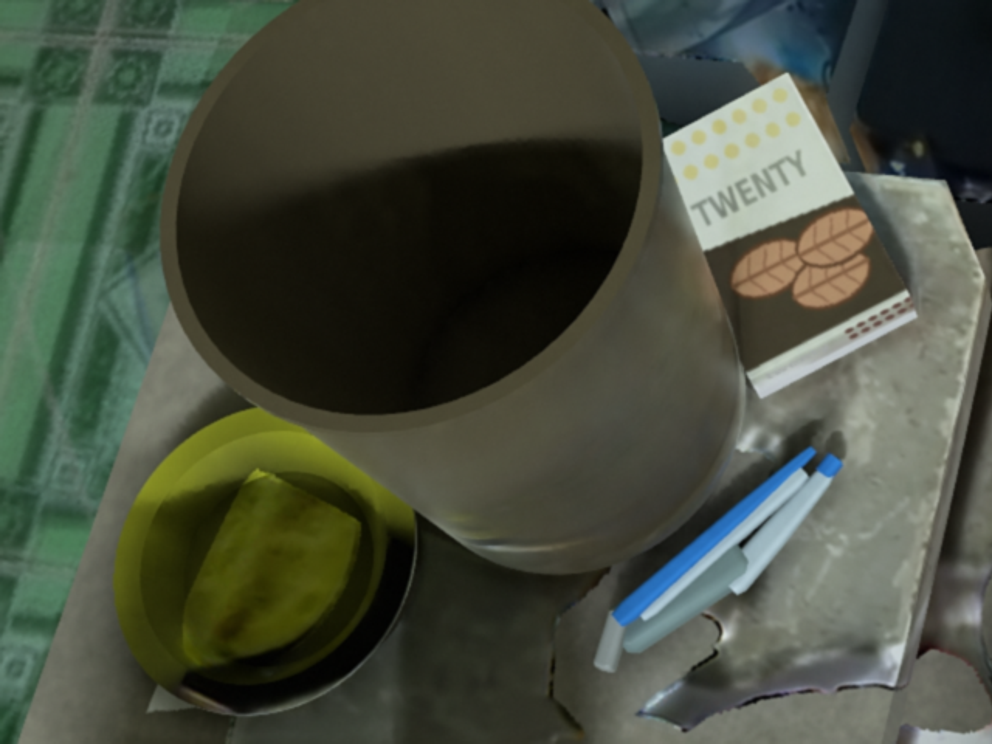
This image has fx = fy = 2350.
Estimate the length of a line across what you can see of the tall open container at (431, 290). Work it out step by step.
Real span ≈ 14.0 cm
Opposite edges: (209, 366), (684, 205)
Span in the image = √((684 - 209)² + (366 - 205)²) = 502 px
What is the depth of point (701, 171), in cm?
81.3
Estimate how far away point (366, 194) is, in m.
0.76
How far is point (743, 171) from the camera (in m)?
0.81
